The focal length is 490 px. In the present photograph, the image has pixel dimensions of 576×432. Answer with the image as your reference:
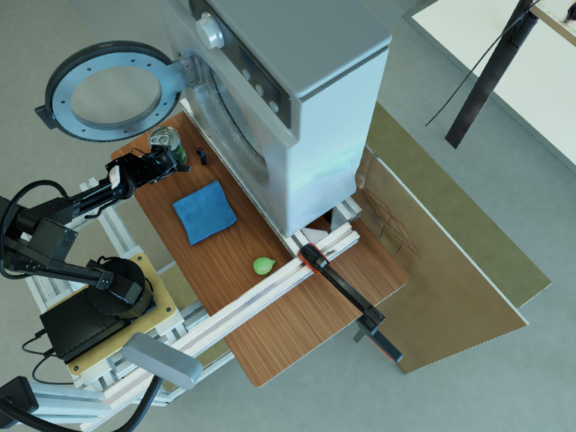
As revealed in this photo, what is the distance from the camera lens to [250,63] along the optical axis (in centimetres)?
61.6

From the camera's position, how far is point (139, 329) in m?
0.872

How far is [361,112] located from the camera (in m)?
0.684

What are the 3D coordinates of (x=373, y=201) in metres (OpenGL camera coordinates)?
(0.176, 0.030, -1.013)

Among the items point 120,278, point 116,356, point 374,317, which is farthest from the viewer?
point 116,356

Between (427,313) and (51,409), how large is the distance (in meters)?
0.794

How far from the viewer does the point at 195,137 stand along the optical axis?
109.7 cm

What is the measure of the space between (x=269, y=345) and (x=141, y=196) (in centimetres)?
42.2

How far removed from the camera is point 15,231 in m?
0.551

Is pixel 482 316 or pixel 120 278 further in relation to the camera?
pixel 482 316

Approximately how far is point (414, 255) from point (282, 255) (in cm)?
26.4

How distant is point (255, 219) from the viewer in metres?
1.018

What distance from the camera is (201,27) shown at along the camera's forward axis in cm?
64.2

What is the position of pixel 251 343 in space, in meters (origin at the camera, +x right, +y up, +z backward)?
(-0.069, -0.242, -0.920)

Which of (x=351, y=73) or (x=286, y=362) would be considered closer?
(x=351, y=73)

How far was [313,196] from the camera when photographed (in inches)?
33.54

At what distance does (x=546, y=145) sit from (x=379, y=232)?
1.176 metres
